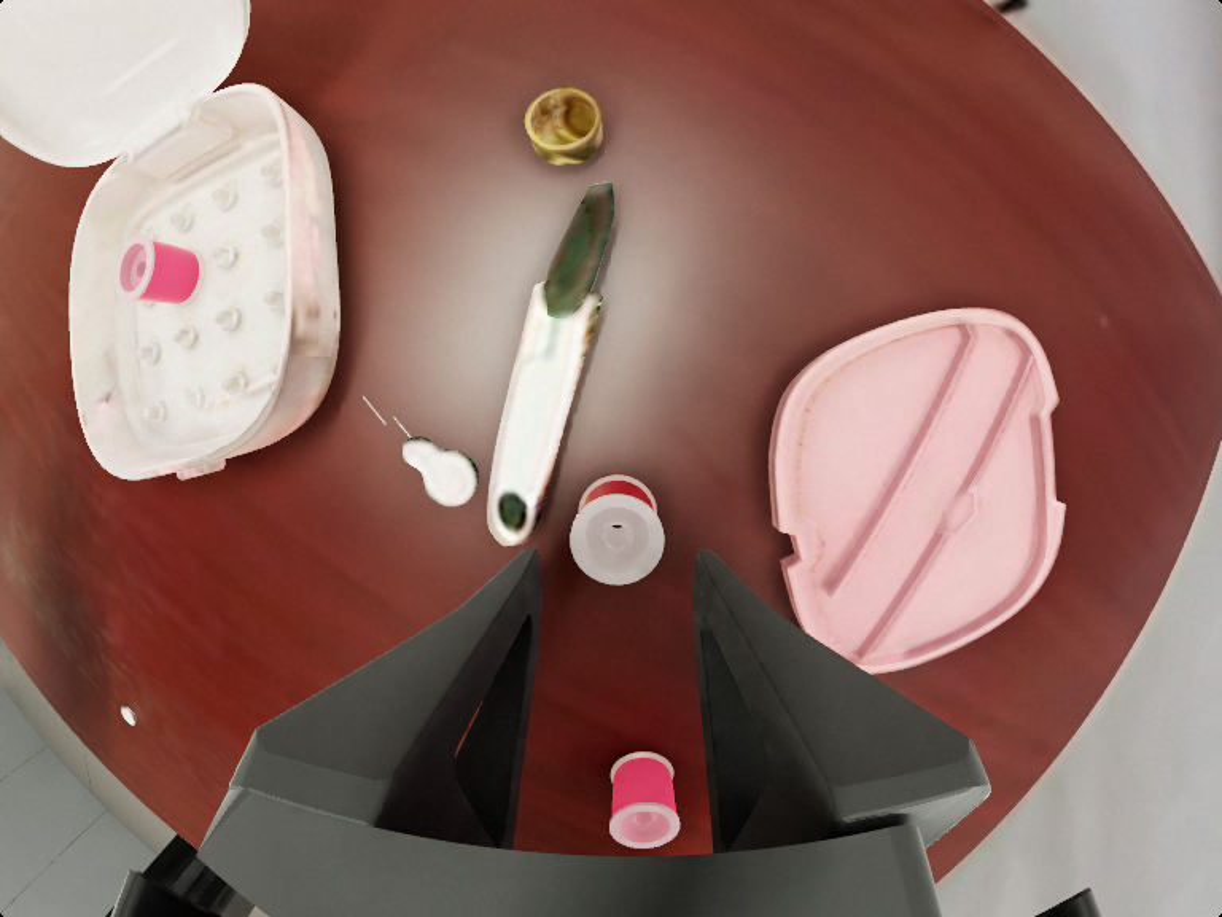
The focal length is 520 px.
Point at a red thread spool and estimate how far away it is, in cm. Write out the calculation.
Location: (616, 497)
Endpoints: (569, 543), (659, 519)
Size in the image = √((659 − 569)² + (543 − 519)²) = 93 px
Physical size ≈ 2.2 cm
Depth = focal length × physical size ÷ size in the image = 520 × 2.2 ÷ 93 = 12.3 cm
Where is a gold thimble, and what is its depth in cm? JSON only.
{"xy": [557, 110], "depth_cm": 13.3}
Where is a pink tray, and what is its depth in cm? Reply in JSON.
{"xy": [875, 513], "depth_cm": 14.7}
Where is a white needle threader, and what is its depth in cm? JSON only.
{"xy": [454, 468], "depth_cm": 14.9}
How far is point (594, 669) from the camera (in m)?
0.160
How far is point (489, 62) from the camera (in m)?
0.132
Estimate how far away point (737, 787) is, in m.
0.083
